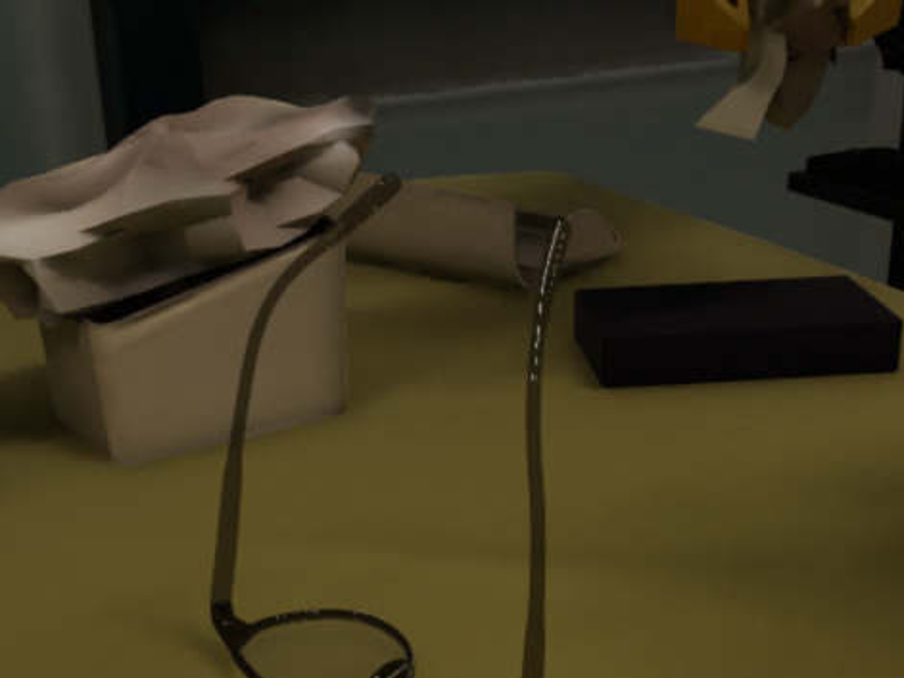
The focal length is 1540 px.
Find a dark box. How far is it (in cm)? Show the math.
Location: (724, 321)
Endpoints: (575, 339), (903, 322)
Span in pixels = √((903 − 575)² + (339 − 322)²) = 328 px
True span ≈ 15.1 cm
Depth = focal length × true span ÷ span in pixels = 1540 × 15.1 ÷ 328 = 70.9 cm
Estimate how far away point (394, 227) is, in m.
0.886
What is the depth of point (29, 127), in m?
1.326
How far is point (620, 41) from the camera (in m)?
1.532
